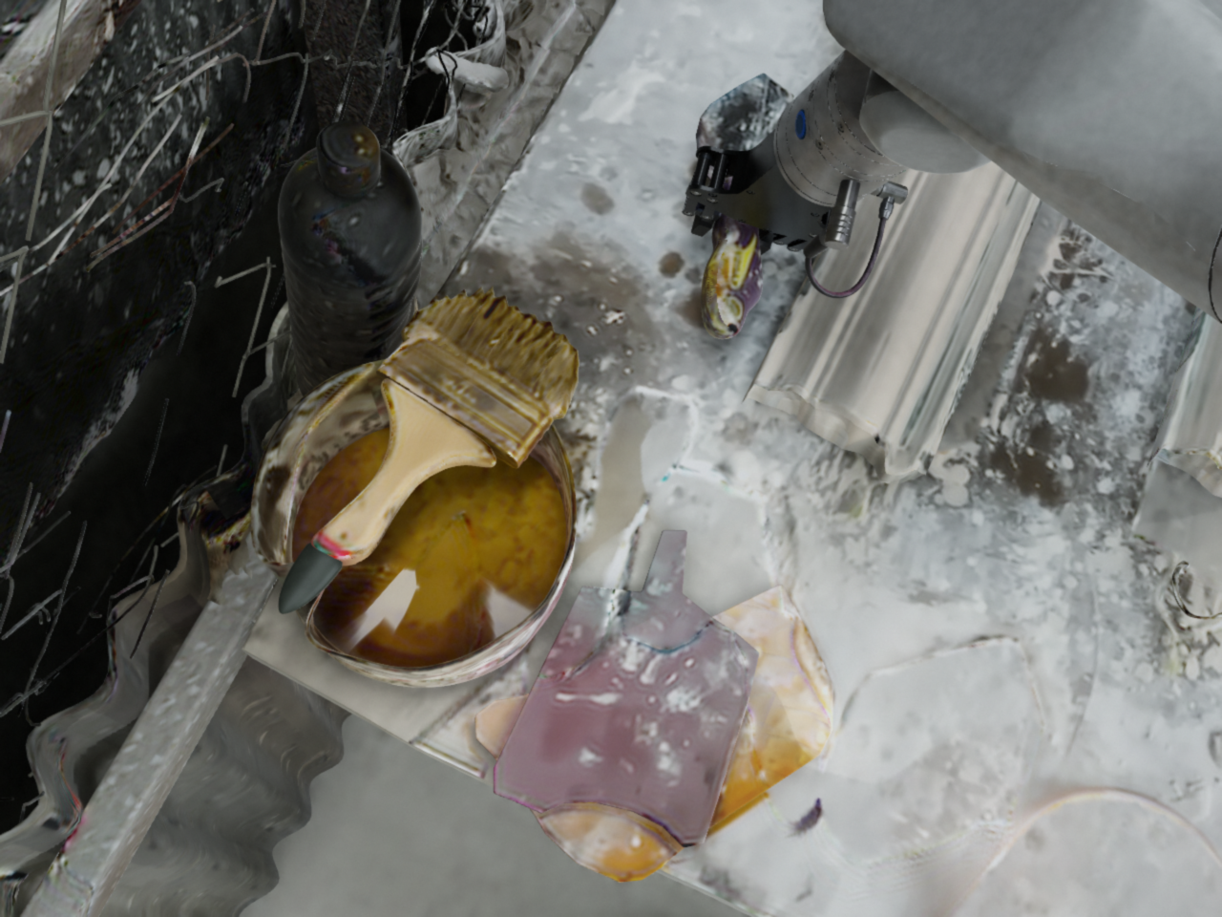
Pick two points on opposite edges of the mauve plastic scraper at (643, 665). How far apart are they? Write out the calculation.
True size ~ 15.2 cm
Edge pixels: (599, 803), (687, 532)
Apparent size = sqrt((687 - 599)**2 + (803 - 532)**2) = 285 px
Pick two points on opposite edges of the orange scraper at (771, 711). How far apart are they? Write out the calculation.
True size ~ 10.6 cm
Edge pixels: (770, 786), (773, 587)
Apparent size = sqrt((773 - 770)**2 + (786 - 587)**2) = 199 px
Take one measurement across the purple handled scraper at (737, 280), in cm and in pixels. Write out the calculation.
True size ~ 3.4 cm
Edge pixels: (703, 273), (762, 285)
Apparent size = sqrt((762 - 703)**2 + (285 - 273)**2) = 60 px
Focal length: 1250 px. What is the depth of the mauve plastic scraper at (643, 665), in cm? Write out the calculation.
Depth = focal length * true size / apparent size = 1250 * 15.2 / 285 = 66.7 cm
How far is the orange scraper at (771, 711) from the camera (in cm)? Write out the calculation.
Depth = focal length * true size / apparent size = 1250 * 10.6 / 199 = 66.6 cm
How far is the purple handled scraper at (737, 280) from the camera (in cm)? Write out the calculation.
Depth = focal length * true size / apparent size = 1250 * 3.4 / 60 = 70.8 cm
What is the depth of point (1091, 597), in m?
0.70
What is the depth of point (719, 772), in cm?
64.2
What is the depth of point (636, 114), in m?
0.80
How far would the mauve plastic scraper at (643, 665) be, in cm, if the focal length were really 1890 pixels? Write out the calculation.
Depth = focal length * true size / apparent size = 1890 * 15.2 / 285 = 100.8 cm
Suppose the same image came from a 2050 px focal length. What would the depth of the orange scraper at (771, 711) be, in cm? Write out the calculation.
Depth = focal length * true size / apparent size = 2050 * 10.6 / 199 = 109.2 cm
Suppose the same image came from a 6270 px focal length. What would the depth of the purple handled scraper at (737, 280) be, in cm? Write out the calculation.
Depth = focal length * true size / apparent size = 6270 * 3.4 / 60 = 355.3 cm
